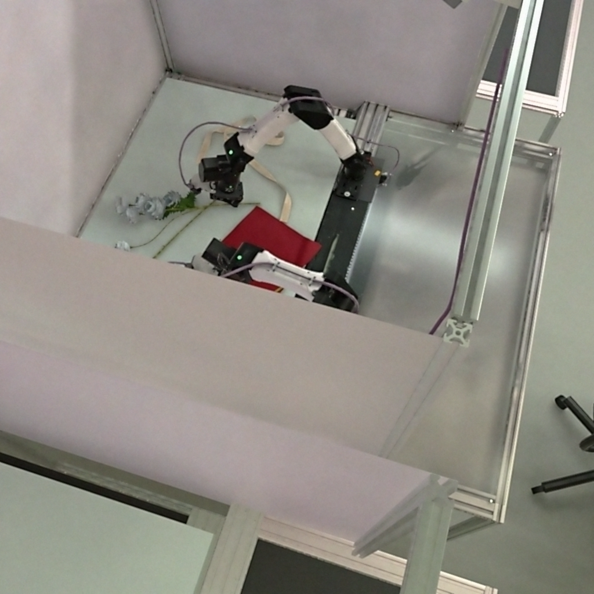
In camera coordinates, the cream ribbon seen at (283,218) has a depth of 1.96 meters.
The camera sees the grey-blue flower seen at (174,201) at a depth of 1.92 meters.
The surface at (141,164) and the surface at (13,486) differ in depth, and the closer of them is the surface at (13,486).
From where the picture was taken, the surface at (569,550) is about 2.25 meters away.
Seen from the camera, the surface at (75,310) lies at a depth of 1.06 meters.
